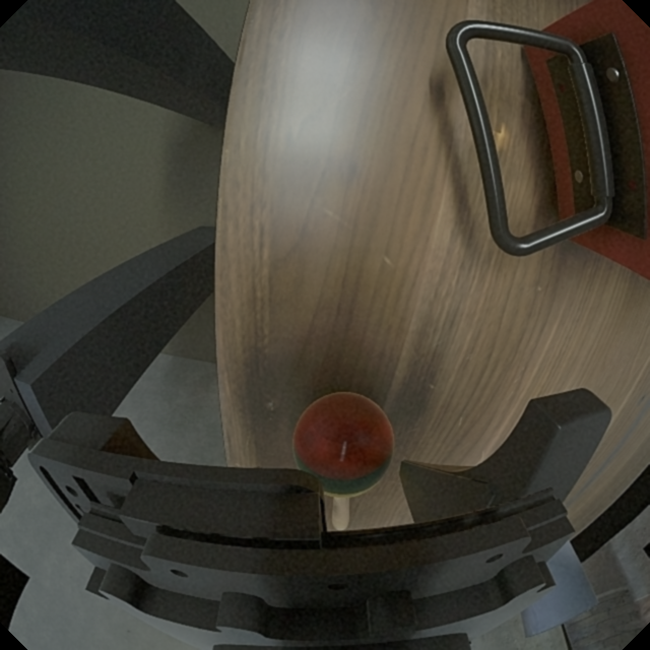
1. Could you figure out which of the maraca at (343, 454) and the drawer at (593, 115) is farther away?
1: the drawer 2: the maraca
2
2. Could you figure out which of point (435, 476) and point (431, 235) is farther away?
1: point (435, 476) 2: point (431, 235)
2
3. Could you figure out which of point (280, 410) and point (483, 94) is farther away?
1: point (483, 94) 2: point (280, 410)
2
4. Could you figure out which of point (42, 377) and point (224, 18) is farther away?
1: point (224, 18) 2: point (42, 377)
1
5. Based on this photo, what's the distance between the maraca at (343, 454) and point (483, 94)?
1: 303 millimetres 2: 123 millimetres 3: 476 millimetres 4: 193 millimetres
4
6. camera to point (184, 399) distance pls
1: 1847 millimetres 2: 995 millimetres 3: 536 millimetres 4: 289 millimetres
2
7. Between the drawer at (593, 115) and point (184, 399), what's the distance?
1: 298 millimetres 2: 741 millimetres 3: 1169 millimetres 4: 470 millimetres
3
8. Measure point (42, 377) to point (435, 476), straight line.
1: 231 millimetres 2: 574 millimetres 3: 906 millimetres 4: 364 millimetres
4
